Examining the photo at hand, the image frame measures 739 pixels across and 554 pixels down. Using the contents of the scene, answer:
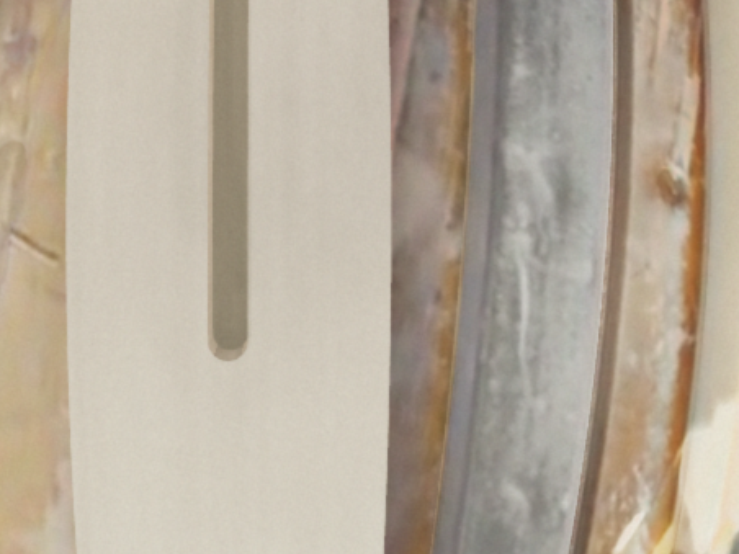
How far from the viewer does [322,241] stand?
200mm

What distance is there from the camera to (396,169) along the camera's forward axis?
0.826 feet

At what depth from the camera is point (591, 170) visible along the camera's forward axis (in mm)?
256

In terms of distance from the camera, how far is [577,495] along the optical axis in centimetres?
26.4

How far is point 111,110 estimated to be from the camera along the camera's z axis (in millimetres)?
191

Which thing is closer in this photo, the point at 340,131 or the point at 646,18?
the point at 340,131

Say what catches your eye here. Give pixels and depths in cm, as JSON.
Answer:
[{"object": "light wooden plank", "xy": [213, 303], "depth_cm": 22.1}]

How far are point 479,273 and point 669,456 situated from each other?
0.099 meters

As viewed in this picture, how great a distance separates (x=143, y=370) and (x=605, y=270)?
0.155 meters

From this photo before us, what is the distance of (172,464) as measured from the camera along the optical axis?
19.6 centimetres

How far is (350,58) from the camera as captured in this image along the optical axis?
200 mm

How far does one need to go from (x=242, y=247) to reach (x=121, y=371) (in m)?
0.050

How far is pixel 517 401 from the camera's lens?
25.4 centimetres

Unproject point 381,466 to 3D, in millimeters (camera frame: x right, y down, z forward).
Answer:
(4, 49, 203)

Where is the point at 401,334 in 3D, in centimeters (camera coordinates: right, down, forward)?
(1.0, 1.8, 25.3)

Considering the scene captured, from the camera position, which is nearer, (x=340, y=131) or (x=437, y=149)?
(x=340, y=131)

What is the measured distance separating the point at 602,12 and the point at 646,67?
0.083 ft
